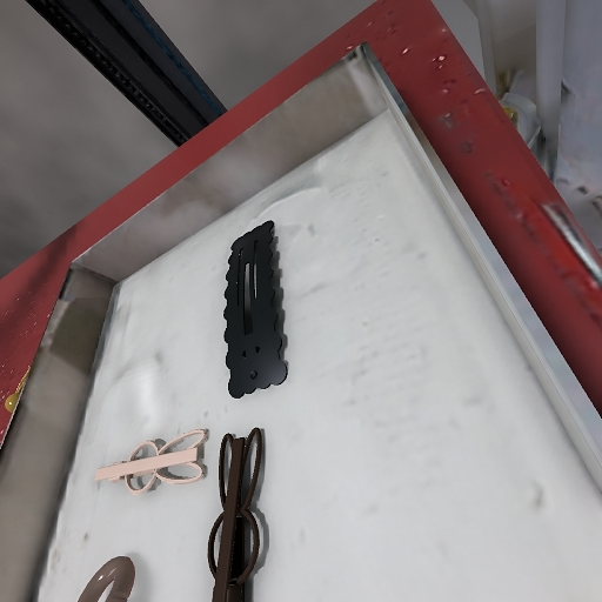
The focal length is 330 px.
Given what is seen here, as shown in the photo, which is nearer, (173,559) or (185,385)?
(173,559)

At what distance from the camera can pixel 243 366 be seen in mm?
127

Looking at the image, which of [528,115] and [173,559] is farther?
[528,115]

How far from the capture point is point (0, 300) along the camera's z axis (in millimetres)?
405

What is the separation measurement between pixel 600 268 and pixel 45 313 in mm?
374

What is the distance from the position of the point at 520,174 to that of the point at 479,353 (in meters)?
0.063

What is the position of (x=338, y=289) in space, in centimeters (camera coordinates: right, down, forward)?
(1.4, -0.4, 12.3)

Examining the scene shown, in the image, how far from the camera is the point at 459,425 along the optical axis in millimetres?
83

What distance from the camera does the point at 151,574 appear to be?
112 mm

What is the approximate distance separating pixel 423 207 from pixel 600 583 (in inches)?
4.11

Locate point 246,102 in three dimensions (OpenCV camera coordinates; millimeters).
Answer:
(-43, -157, 257)

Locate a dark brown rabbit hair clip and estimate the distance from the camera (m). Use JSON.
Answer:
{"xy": [231, 535], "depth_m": 0.095}

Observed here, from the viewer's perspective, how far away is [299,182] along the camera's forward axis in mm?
167

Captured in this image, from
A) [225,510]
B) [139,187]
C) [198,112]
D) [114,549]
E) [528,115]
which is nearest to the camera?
[225,510]

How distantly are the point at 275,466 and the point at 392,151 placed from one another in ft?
0.432

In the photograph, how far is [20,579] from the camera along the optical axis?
0.455 feet

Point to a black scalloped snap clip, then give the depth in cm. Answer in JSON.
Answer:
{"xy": [243, 380], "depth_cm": 12.5}

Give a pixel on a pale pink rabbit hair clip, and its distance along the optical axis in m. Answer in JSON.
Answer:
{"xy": [116, 474], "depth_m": 0.132}

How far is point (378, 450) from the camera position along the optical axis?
0.296 ft

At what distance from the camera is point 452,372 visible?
0.292 feet
